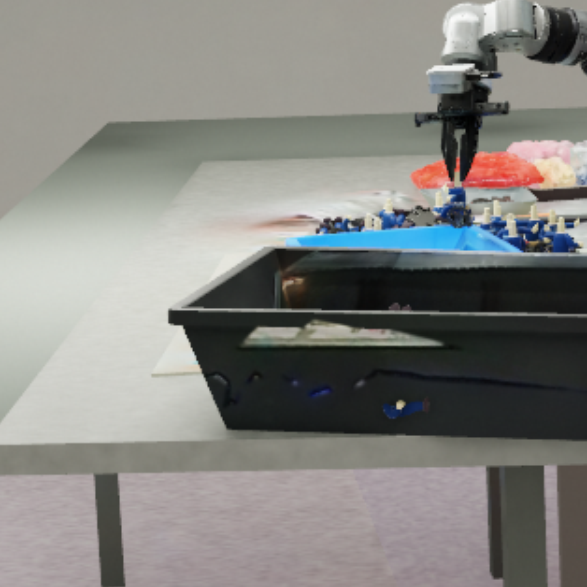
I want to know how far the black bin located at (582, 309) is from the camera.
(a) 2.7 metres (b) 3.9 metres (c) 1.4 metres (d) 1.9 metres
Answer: a
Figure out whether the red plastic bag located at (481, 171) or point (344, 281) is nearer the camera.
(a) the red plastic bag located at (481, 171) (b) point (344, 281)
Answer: b
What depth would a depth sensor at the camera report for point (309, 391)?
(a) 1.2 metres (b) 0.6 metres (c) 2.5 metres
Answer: c
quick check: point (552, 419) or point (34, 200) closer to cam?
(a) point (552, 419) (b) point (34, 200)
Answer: a
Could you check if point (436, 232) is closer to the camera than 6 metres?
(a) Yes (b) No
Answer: a
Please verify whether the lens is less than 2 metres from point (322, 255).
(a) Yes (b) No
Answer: b
